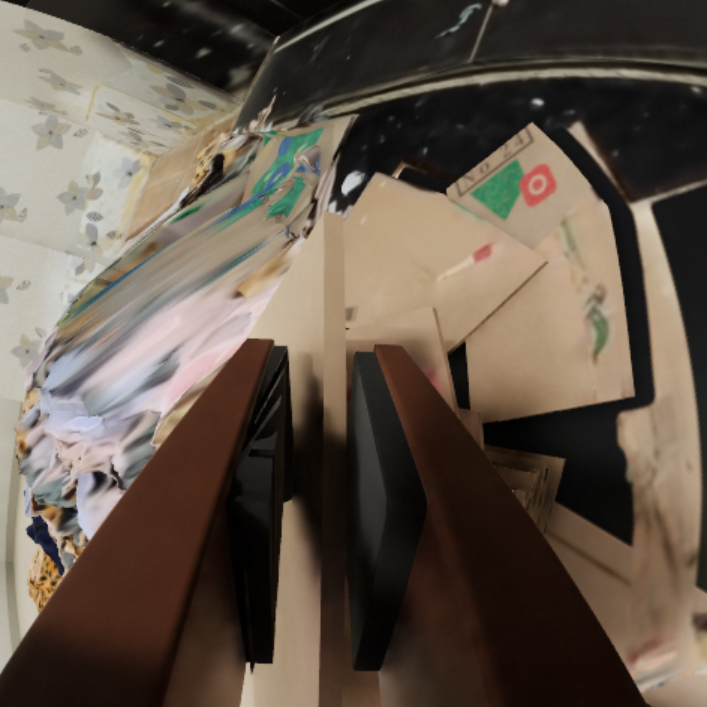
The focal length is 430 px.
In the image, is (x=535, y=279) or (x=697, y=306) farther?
(x=535, y=279)

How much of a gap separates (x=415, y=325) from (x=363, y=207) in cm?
19.0

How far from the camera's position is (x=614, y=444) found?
173mm

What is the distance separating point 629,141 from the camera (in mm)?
194

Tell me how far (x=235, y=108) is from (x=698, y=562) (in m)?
0.78

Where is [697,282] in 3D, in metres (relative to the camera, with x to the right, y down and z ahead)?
(0.166, -0.038, 0.159)

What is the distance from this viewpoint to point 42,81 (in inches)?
23.30

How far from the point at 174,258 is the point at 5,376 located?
937 mm

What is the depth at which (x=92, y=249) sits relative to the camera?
3.279 feet

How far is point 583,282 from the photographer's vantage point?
19.8cm

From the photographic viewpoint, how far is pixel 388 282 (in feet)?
0.95

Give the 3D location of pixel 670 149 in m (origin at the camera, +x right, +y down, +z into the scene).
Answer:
(0.178, -0.117, 0.175)

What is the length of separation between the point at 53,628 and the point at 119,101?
95.8 cm

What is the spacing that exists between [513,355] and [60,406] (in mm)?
341

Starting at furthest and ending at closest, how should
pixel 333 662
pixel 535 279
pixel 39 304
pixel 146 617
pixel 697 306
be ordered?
pixel 39 304
pixel 535 279
pixel 697 306
pixel 333 662
pixel 146 617

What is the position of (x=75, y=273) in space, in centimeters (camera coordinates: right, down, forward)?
(-73.8, -23.4, 96.8)

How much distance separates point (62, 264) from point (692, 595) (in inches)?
50.21

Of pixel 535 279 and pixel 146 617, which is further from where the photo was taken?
pixel 535 279

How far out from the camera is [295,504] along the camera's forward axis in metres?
0.07

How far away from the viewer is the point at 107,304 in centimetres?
35.1

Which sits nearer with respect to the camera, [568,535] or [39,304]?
[568,535]

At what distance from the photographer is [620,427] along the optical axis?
0.567 ft

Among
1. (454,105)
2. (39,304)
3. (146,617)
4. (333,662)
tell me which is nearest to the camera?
(146,617)
